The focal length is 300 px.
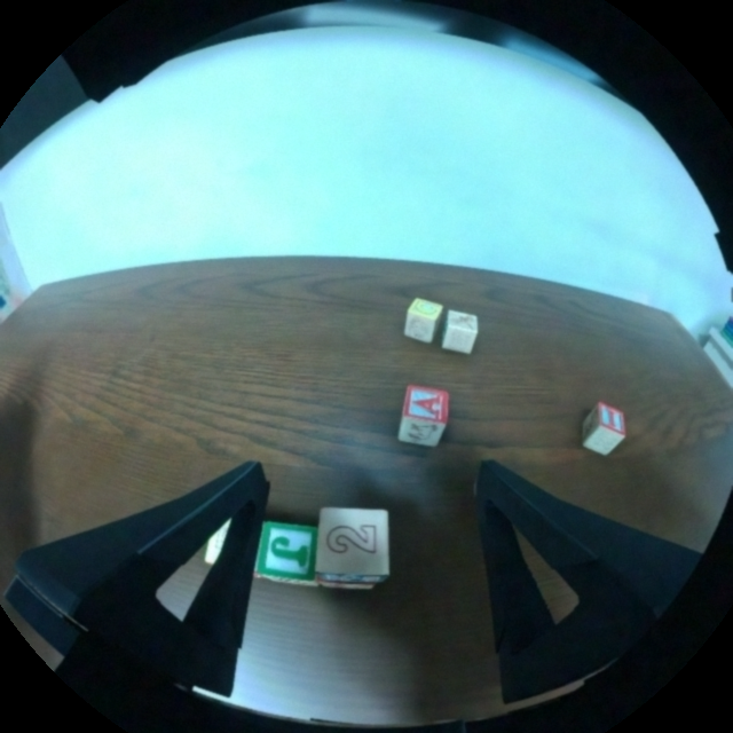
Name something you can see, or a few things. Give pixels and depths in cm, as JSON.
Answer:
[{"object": "letter block", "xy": [422, 408], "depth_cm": 20.3}]

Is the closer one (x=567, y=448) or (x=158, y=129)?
(x=567, y=448)

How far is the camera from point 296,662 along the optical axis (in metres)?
0.103

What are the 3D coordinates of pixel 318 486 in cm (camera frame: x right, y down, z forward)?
(-3.2, 8.0, 18.8)

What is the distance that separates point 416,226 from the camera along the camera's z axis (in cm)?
47.3

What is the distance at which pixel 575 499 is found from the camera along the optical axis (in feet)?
0.580

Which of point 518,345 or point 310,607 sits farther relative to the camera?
point 518,345

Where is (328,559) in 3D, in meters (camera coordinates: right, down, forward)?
(-0.015, 0.078, 0.104)

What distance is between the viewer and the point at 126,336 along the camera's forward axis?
11.56 inches

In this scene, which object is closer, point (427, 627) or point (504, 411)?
point (427, 627)

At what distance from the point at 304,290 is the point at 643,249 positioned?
0.710 meters

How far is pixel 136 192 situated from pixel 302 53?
404mm

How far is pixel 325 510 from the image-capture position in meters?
0.120

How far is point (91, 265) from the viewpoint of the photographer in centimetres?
50.0

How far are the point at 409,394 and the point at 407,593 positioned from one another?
13.3cm

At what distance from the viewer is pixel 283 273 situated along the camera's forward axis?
1.329ft

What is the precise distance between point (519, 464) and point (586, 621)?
0.637 feet

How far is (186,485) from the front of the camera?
17.7cm
